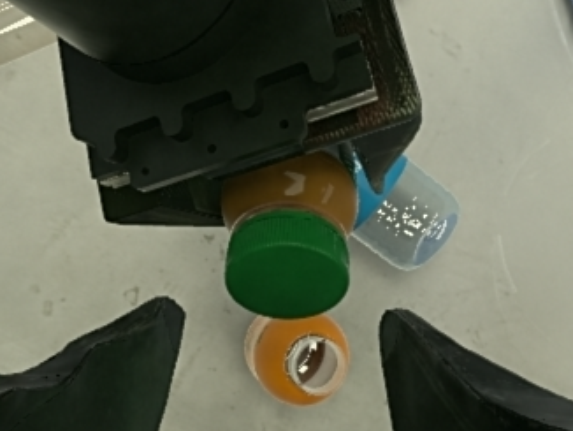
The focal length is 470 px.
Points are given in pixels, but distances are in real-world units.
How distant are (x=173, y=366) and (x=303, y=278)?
0.05m

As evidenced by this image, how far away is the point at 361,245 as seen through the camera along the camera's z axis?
1.327ft

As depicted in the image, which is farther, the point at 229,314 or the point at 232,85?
the point at 229,314

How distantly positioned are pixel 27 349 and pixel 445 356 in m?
0.34

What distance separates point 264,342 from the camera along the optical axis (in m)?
0.30

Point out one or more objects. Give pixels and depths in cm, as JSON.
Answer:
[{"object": "orange plastic bottle", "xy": [311, 365], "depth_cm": 37.8}]

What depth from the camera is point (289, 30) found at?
0.12 m

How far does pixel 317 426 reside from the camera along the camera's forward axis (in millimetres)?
373

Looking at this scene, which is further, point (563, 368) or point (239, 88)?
point (563, 368)

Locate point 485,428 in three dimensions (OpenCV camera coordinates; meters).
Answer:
(0.032, 0.034, 0.072)

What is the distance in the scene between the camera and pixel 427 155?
430mm

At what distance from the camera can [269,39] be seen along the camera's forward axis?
0.12m

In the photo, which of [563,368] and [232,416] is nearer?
[232,416]

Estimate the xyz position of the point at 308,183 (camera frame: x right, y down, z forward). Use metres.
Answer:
(0.008, -0.010, 0.159)

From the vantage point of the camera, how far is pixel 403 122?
0.12m

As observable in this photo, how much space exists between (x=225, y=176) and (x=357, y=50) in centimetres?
4.9

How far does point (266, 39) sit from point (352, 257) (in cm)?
30.2

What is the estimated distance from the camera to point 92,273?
1.189 ft
